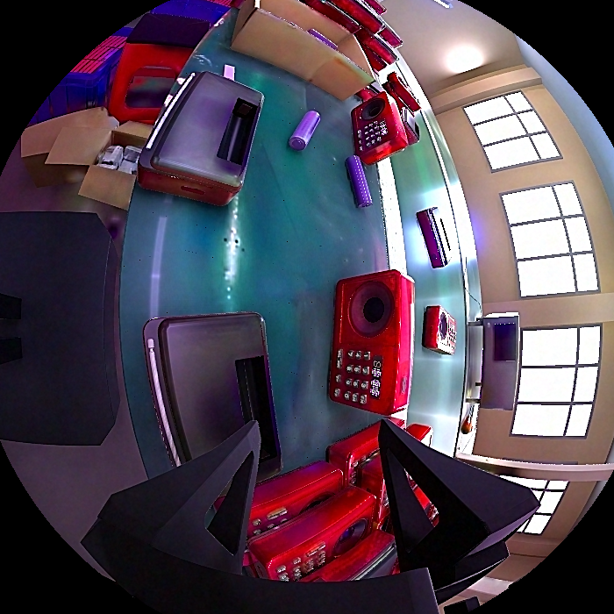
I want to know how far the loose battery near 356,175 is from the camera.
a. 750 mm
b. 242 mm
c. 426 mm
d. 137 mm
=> b. 242 mm
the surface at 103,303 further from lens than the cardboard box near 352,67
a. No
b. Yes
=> b. Yes
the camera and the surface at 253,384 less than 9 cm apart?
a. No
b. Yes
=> a. No
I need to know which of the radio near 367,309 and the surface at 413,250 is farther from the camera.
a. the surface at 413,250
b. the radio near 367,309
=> a. the surface at 413,250
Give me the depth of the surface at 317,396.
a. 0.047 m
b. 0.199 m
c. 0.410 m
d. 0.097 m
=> b. 0.199 m
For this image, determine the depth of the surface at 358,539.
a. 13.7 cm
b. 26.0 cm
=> a. 13.7 cm
